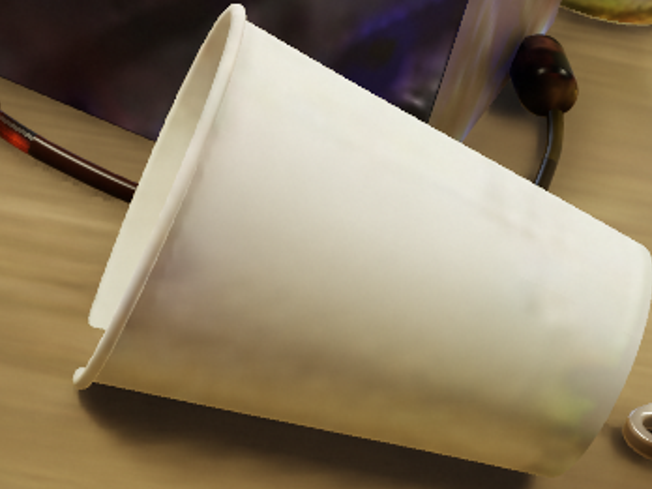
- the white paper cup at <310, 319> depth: 52.6 centimeters
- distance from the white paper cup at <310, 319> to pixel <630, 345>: 7.2 centimeters
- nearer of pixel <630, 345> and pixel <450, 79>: Pixel <630, 345>
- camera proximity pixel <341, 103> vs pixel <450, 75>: Pixel <341, 103>
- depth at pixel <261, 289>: 52.3 centimeters
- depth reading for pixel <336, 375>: 53.5 centimeters
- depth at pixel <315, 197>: 52.1 centimeters
